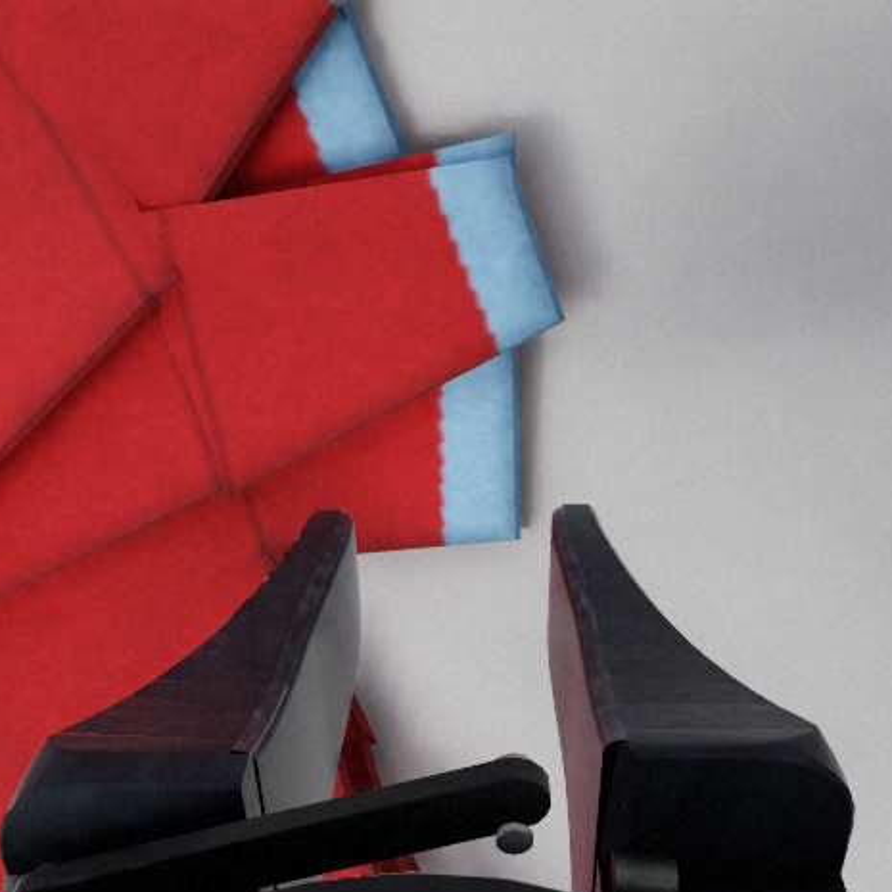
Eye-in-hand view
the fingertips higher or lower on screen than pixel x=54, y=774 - Higher
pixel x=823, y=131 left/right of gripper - Right
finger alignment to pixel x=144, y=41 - Left 0.06 meters, then up 0.07 meters
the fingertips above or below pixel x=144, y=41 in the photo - Below
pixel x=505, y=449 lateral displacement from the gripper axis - Right 0.01 meters
